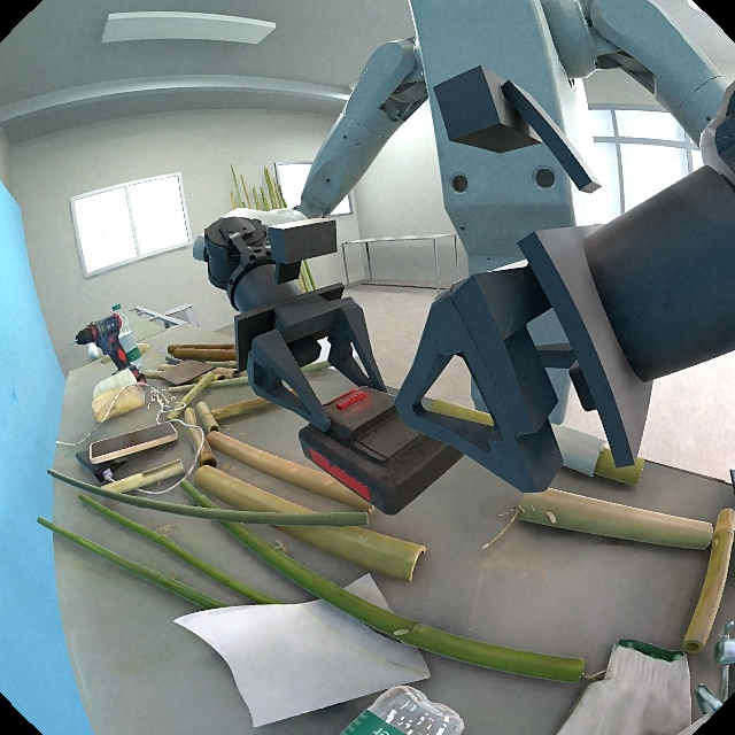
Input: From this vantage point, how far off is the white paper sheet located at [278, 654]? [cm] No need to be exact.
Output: 19 centimetres
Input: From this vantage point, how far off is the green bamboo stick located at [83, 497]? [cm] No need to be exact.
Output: 37 centimetres
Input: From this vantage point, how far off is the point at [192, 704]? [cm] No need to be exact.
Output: 15 centimetres
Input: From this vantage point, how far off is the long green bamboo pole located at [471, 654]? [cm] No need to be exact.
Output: 18 centimetres
